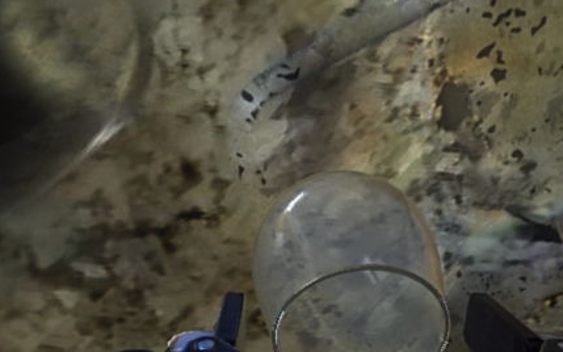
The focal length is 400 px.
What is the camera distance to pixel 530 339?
0.11 meters

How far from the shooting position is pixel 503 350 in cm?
12.2

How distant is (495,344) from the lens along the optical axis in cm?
12.7

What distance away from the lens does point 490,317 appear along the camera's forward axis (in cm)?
13.2

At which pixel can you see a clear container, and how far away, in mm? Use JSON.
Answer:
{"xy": [326, 284], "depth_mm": 225}
